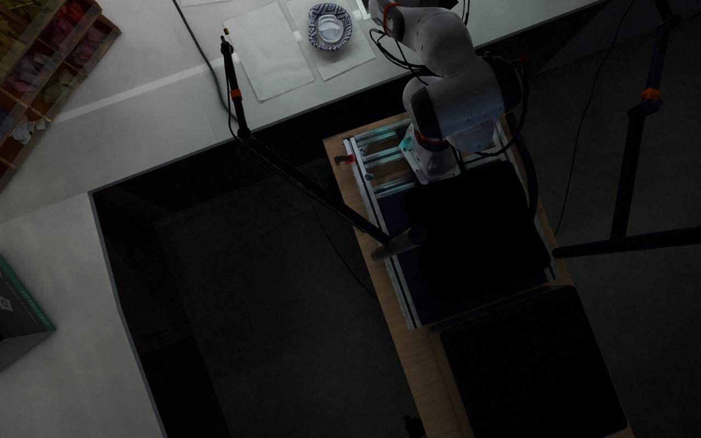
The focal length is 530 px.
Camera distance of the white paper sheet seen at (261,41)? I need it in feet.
5.4 feet.
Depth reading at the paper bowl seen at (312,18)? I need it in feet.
5.3 feet.
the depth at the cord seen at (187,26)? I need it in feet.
5.1 feet.
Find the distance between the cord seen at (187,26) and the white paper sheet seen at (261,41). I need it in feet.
0.7 feet.
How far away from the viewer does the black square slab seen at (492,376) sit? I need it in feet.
4.7 feet.
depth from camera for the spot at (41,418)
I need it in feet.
4.8 feet.
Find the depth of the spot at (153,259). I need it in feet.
6.8 feet.
